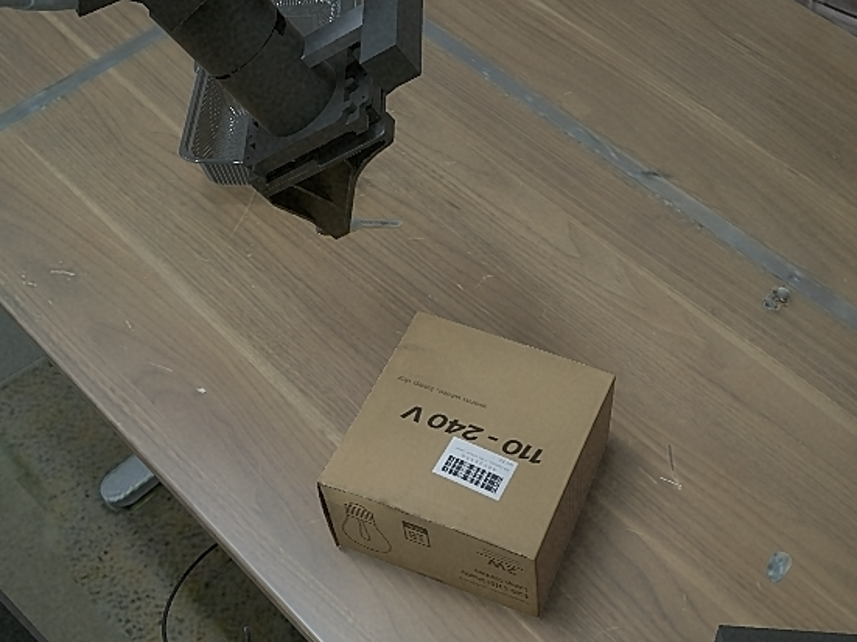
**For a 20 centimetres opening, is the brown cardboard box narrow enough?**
Yes

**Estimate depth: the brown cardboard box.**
About 79.1 centimetres

